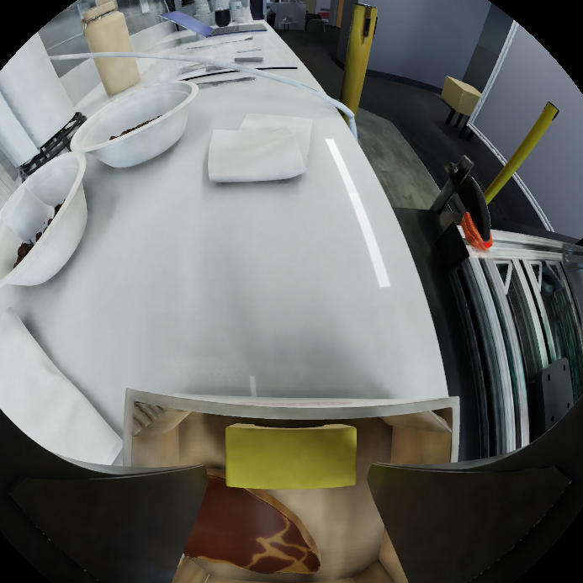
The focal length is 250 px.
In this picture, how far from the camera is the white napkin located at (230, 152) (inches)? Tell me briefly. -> Roughly 7.8 in from the viewpoint.
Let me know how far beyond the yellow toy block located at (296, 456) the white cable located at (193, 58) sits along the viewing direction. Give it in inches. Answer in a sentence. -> My estimate is 4.3 in.
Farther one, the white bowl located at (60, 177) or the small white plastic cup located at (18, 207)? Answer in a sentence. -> I think the white bowl.
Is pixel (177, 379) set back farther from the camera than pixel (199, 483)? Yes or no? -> yes
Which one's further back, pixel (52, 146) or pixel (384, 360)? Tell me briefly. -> Pixel (52, 146), by depth.
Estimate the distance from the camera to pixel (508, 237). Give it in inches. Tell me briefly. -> Somewhere near 8.1 in.
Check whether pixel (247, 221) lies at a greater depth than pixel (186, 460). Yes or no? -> yes
